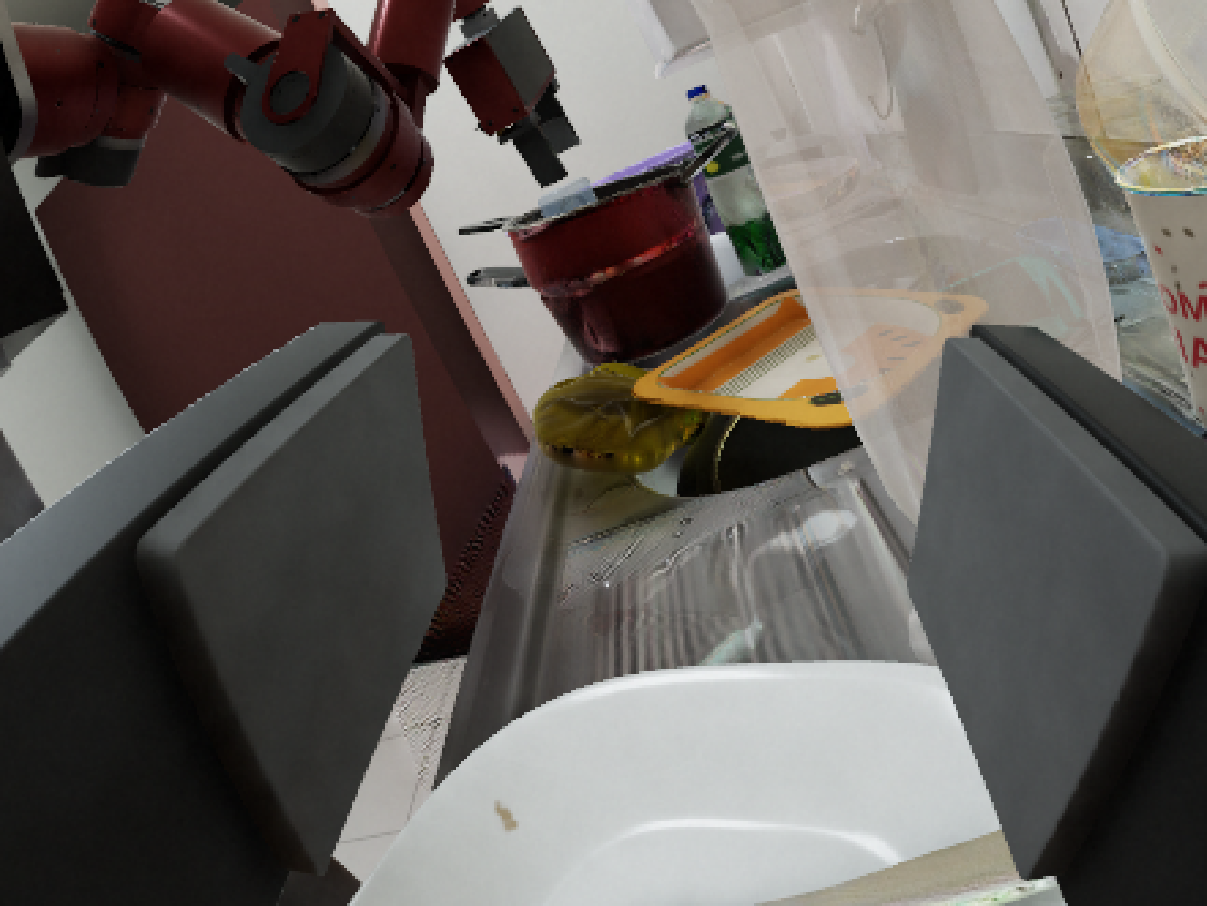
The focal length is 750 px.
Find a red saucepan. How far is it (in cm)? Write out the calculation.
Position in the image: (681, 274)
Edge pixels: (568, 338), (720, 271)
Apparent span = √((720 − 568)² + (338 − 271)²) = 166 px
True span ≈ 16.1 cm
Depth = focal length × true span ÷ apparent span = 750 × 16.1 ÷ 166 = 72.7 cm
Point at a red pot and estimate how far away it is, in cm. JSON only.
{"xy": [621, 244], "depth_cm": 64.3}
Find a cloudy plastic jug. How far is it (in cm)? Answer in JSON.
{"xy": [932, 145], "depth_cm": 18.7}
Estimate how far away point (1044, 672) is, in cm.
4.2
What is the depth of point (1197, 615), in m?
0.03
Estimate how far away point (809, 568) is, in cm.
32.5
